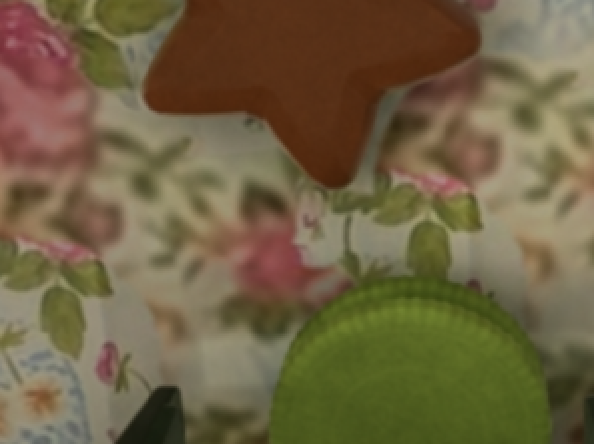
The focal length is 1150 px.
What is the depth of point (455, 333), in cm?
17.4
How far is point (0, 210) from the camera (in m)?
0.182
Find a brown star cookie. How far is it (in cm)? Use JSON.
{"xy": [286, 6], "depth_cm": 16.0}
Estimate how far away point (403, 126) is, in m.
0.178
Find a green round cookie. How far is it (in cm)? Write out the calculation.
Position in the image: (411, 431)
Endpoints: (271, 409), (549, 409)
Size in the image = 549 - 271 = 278 px
Actual size ≈ 4.3 cm
Distance from the camera = focal length · actual size / size in the image = 1150 · 4.3 / 278 = 17.8 cm
